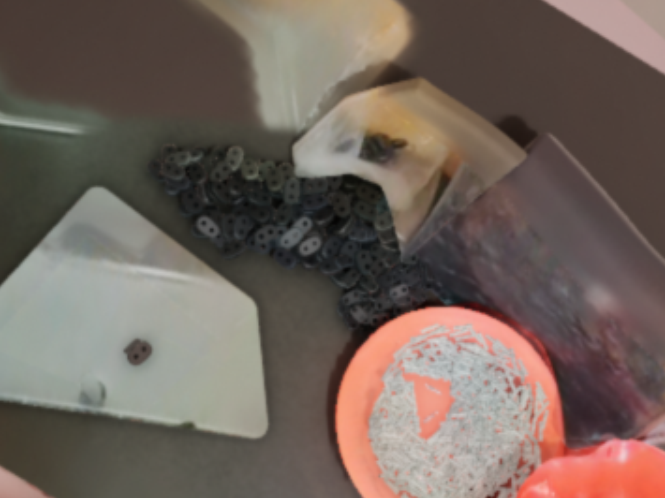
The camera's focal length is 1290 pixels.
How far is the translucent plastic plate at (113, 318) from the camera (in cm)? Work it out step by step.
True size ≈ 17.7 cm
Endpoints: (99, 415), (131, 208)
Apparent size = √((131 - 99)² + (415 - 208)²) = 209 px
Distance from the camera = focal length × true size / apparent size = 1290 × 17.7 / 209 = 109.2 cm
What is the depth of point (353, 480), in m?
1.024
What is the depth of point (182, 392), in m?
1.042
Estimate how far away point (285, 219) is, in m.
1.075
